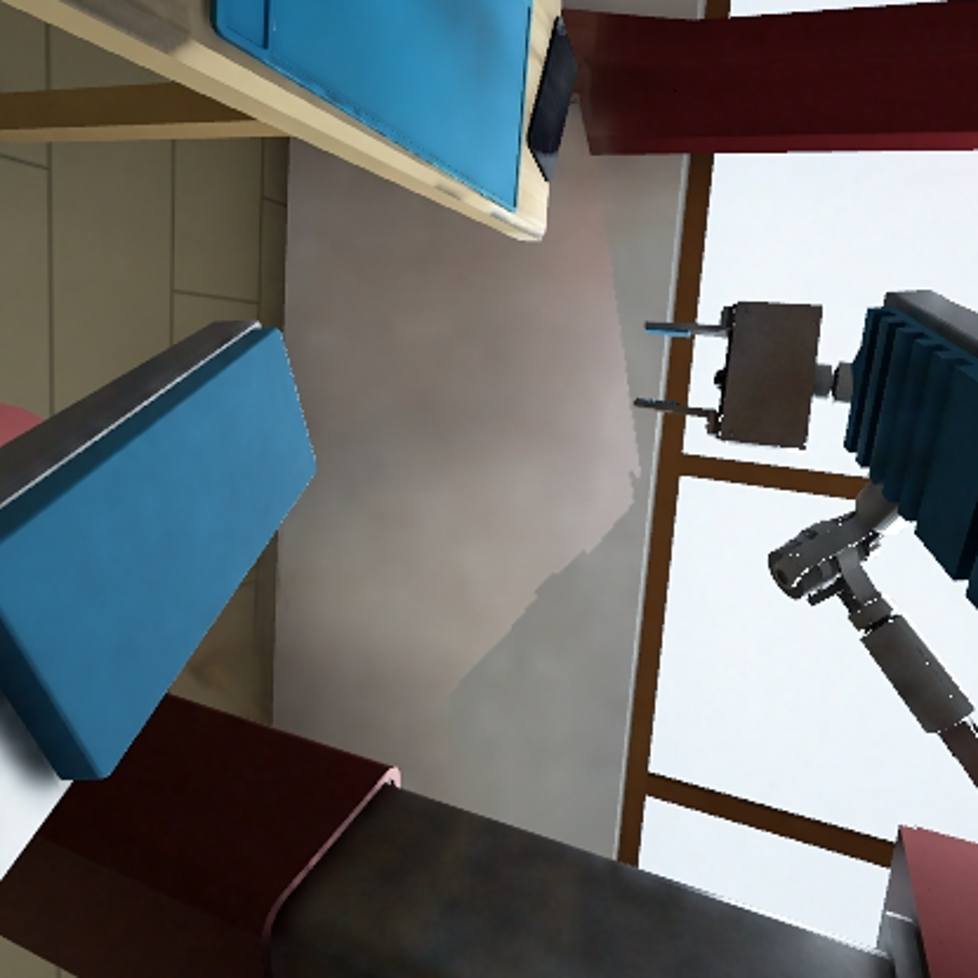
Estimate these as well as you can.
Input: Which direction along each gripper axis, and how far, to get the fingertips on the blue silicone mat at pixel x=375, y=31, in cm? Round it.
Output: left by 13 cm, up by 8 cm, forward by 41 cm
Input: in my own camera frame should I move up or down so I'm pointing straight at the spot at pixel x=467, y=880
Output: down
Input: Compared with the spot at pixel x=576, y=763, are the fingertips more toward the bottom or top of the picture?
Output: top
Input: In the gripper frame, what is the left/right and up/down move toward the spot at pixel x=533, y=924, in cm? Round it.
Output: left by 3 cm, down by 41 cm
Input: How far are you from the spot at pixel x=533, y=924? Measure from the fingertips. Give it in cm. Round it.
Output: approx. 43 cm
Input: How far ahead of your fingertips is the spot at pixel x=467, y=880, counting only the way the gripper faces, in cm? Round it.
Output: approx. 15 cm
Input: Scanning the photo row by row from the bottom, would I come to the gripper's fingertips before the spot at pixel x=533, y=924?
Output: no
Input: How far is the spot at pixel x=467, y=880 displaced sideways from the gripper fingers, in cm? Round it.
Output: left by 7 cm
